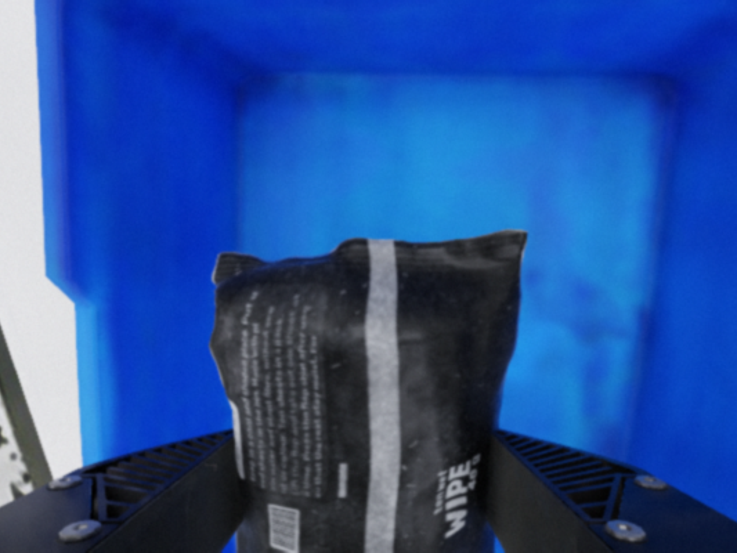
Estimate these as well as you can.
Nearer to camera: the point at (309, 257), or the point at (331, 152)?
Options: the point at (309, 257) | the point at (331, 152)
=> the point at (309, 257)
Out of the point at (418, 15) and the point at (24, 483), which one is the farther away?
Options: the point at (418, 15) | the point at (24, 483)
=> the point at (24, 483)
In the actual world, the point at (191, 145) is how far from the point at (331, 152)?
Options: 1.2 in | 2.3 in | 4.4 in
=> 2.3 in
Where along the depth axis is the point at (527, 133), counting from the camera?
Options: 3.1 in | 10.2 in | 6.8 in | 4.6 in
=> 6.8 in
